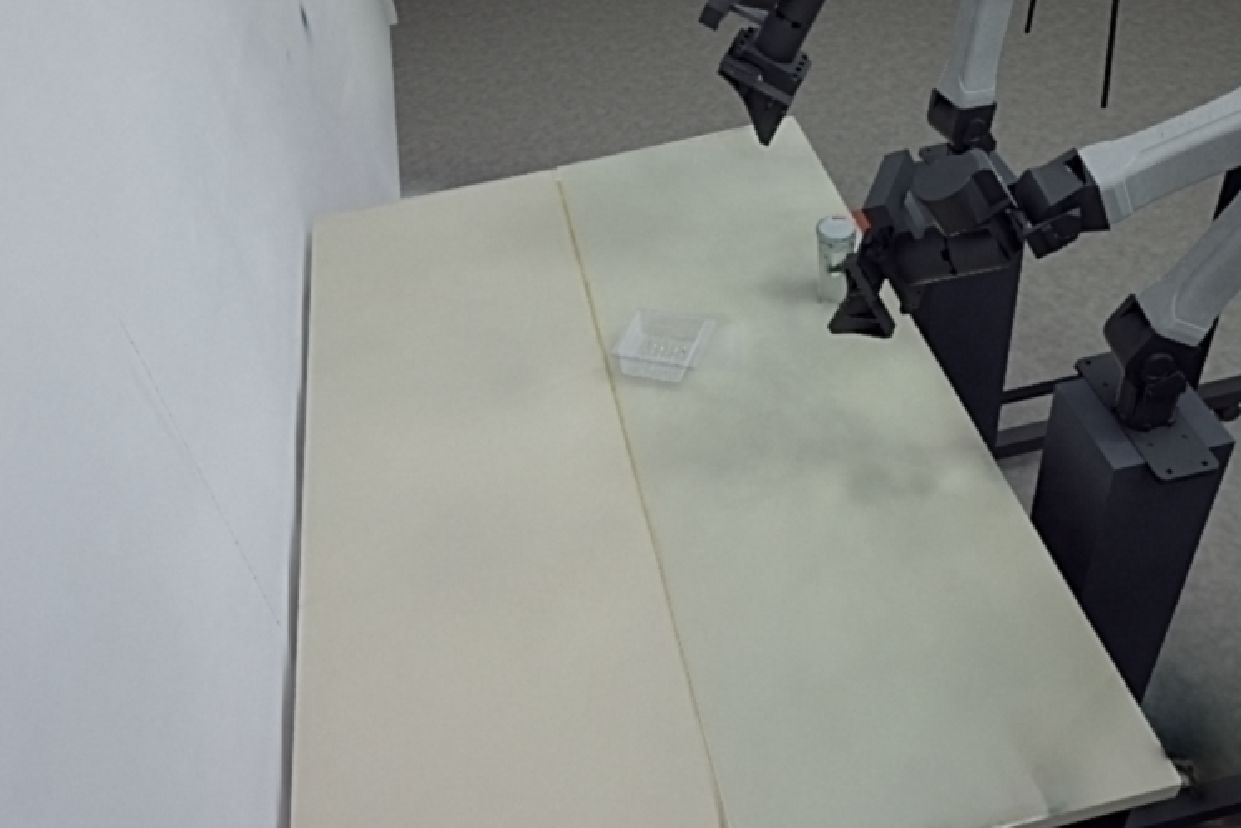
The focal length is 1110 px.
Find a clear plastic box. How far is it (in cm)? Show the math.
Position in the image: (642, 346)
Edges: (620, 338), (704, 351)
Span in the image = sqrt((704 - 620)^2 + (351 - 338)^2) = 85 px
Real span: about 11.6 cm
Depth = focal length * real span / span in the image = 1110 * 11.6 / 85 = 151.5 cm
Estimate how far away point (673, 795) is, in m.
1.049
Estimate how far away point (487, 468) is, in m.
1.386
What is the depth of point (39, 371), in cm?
81.8
